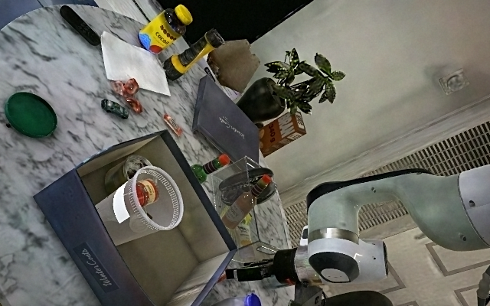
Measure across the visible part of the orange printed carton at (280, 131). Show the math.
Physical span ≈ 10.9 cm
Endpoints: (274, 120), (287, 143)
Span in pixels = √((287 − 274)² + (143 − 120)²) = 26 px
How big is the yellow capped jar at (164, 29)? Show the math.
Physical span ≈ 13.5 cm
Endpoints: (142, 46), (178, 19)
Span in pixels = √((178 − 142)² + (46 − 19)²) = 45 px
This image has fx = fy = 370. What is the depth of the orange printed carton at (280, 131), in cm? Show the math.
Distance from the camera = focal length × physical span ÷ span in pixels = 370 × 10.9 ÷ 26 = 155.1 cm
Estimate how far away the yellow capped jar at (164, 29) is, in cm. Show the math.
Distance from the camera = focal length × physical span ÷ span in pixels = 370 × 13.5 ÷ 45 = 111.0 cm
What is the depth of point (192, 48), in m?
1.08
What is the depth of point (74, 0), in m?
1.48
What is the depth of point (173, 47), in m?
1.25
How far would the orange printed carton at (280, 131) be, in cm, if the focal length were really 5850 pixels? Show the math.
Distance from the camera = focal length × physical span ÷ span in pixels = 5850 × 10.9 ÷ 26 = 2452.5 cm
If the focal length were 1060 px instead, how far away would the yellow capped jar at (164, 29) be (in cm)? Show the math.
Distance from the camera = focal length × physical span ÷ span in pixels = 1060 × 13.5 ÷ 45 = 318.0 cm
